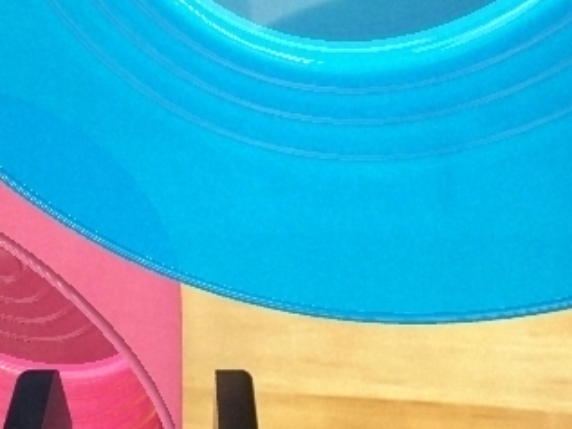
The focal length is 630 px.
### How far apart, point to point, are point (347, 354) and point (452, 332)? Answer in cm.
2.6 centimeters.

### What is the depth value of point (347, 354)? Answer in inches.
6.3 inches.

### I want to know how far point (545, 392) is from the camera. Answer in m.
0.159 meters.

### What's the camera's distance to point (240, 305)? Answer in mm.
155 millimeters.

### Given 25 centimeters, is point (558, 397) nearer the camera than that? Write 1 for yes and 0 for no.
1

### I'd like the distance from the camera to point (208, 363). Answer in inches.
6.7 inches.

